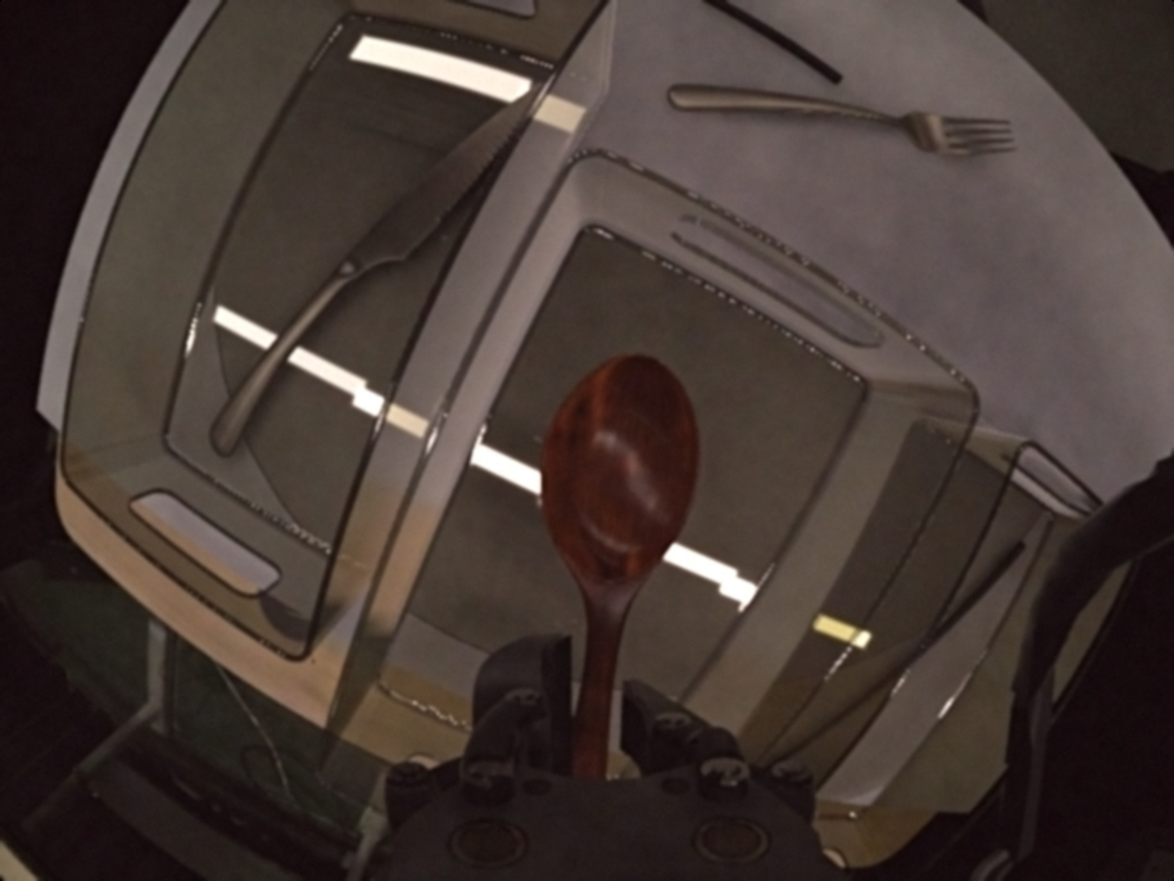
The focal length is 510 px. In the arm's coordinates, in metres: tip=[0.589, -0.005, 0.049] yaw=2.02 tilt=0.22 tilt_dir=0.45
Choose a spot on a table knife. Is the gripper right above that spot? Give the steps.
Table knife: pixel (471, 164)
Spot straight below the gripper: (593, 609)
Error right in the picture ≈ -0.051 m
Error up in the picture ≈ 0.196 m
Picture right, in the arm's axes = (cos(yaw), sin(yaw)) = (cos(2.02), sin(2.02)) = (-0.434, 0.901)
Picture up, in the arm's axes = (-sin(yaw), cos(yaw)) = (-0.901, -0.434)
Move = error right × picture right + error up × picture up = -0.051 × (-0.434, 0.901) + 0.196 × (-0.901, -0.434) = (-0.154, -0.131) m
Target = tip + move = (0.589, -0.005) + (-0.154, -0.131) = (0.435, -0.136) m
Distance to move = √((-0.154)² + (-0.131)²) = 0.202 m
Lined up (within 0.02 m)? 0.202 ≥ 0.02, so no
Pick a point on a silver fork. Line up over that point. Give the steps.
Silver fork: pixel (917, 123)
Spot straight below the gripper: (593, 609)
Error right in the picture ≈ 0.167 m
Error up in the picture ≈ 0.245 m
Picture right, in the arm's axes = (cos(yaw), sin(yaw)) = (cos(2.02), sin(2.02)) = (-0.434, 0.901)
Picture up, in the arm's axes = (-sin(yaw), cos(yaw)) = (-0.901, -0.434)
Move = error right × picture right + error up × picture up = 0.167 × (-0.434, 0.901) + 0.245 × (-0.901, -0.434) = (-0.293, 0.044) m
Target = tip + move = (0.589, -0.005) + (-0.293, 0.044) = (0.296, 0.039) m
Distance to move = √((-0.293)² + 0.044²) = 0.296 m
Lined up to begin with (within 0.02 m)? 0.296 ≥ 0.02, so no
